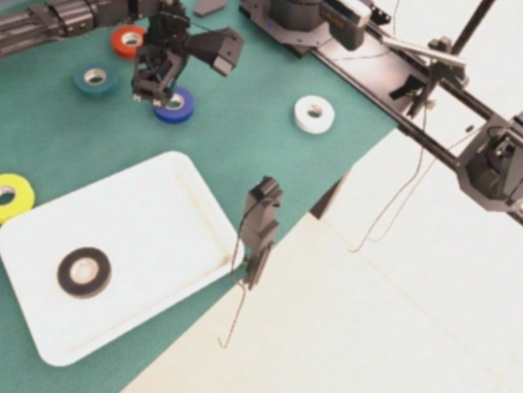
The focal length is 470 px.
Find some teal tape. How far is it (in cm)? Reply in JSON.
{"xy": [80, 74], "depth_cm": 85.3}
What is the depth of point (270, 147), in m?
0.87
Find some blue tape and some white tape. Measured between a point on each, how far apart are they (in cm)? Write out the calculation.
Blue tape: at (166, 118), depth: about 84.0 cm
White tape: at (325, 119), depth: about 90.2 cm
Offset across the image: about 28.9 cm
Depth offset = 90.2 - 84.0 = 6.2 cm
Total distance = sqrt(offset across the image^2 + depth offset^2) = sqrt(28.9^2 + 6.2^2) = 29.6 cm
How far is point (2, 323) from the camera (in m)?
0.63
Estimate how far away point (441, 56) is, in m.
0.76
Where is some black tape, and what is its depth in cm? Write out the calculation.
Pixel: (73, 288)
Edge pixels: (67, 255), (102, 290)
Apparent size = sqrt((102 - 67)^2 + (290 - 255)^2) = 49 px
Physical size: about 7.3 cm
Depth = focal length * physical size / apparent size = 470 * 7.3 / 49 = 70.0 cm
